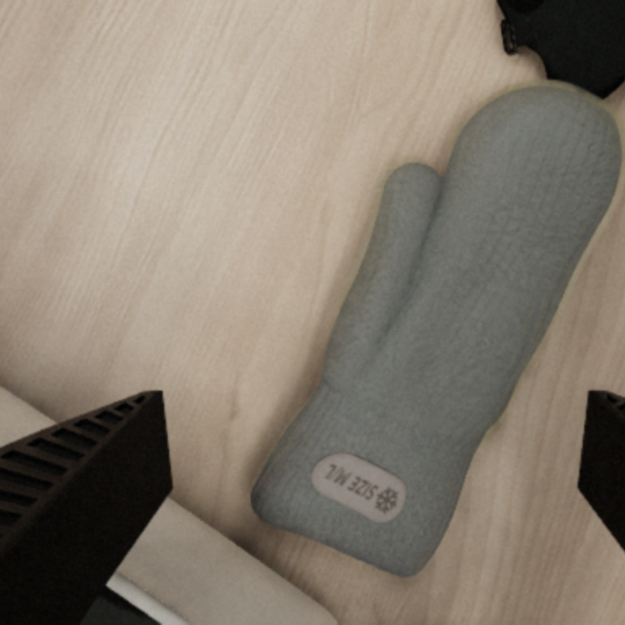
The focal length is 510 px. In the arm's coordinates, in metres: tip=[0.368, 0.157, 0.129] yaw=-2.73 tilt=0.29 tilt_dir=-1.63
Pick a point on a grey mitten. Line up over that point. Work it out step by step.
Grey mitten: at (433, 368)
Spot straight below the gripper: (356, 379)
Error right in the picture: about 0.032 m
Error up in the picture: about 0.003 m
Picture right, in the arm's axes = (cos(yaw), sin(yaw)) = (cos(-2.73), sin(-2.73)) = (-0.916, -0.400)
Picture up, in the arm's axes = (-sin(yaw), cos(yaw)) = (0.400, -0.916)
Move = error right * picture right + error up * picture up = 0.032 * (-0.916, -0.400) + 0.003 * (0.400, -0.916) = (-0.028, -0.016) m
Goal = tip + move = (0.368, 0.157) + (-0.028, -0.016) = (0.340, 0.141) m
Distance to move = sqrt((-0.028)^2 + (-0.016)^2) = 0.032 m
Lined up before moving (within 0.02 m)? 0.032 >= 0.02, so no
